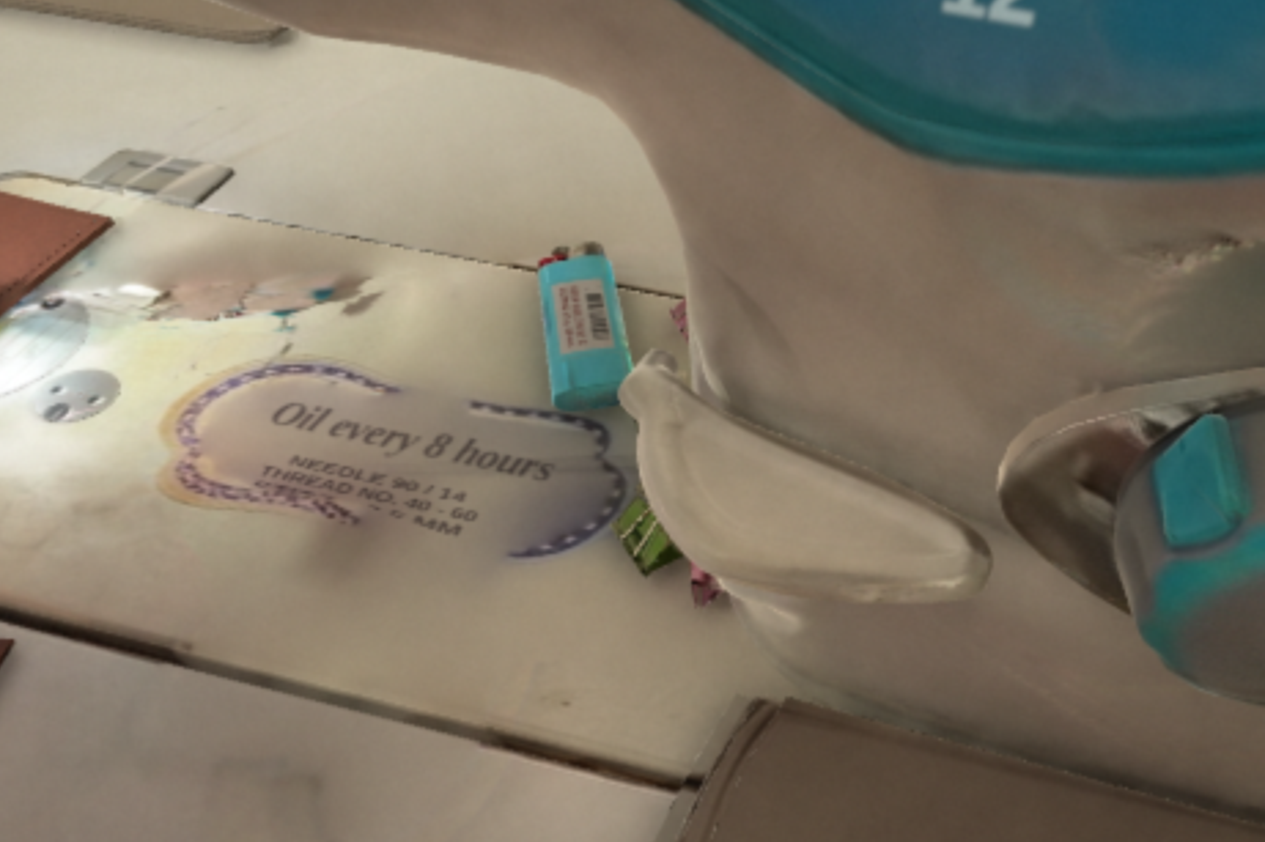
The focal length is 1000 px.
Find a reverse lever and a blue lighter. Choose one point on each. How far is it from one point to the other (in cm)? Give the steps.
Reverse lever: pixel (755, 484), depth ≈ 16.6 cm
Blue lighter: pixel (569, 314), depth ≈ 32.8 cm
Offset across the image ≈ 8.3 cm
Depth offset = 32.8 - 16.6 = 16.2 cm
Distance = sqrt(offset across the image^2 + depth offset^2) = sqrt(8.3^2 + 16.2^2) = 18.2 cm
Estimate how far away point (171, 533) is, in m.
0.273
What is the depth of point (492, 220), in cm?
38.6
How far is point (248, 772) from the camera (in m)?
0.230
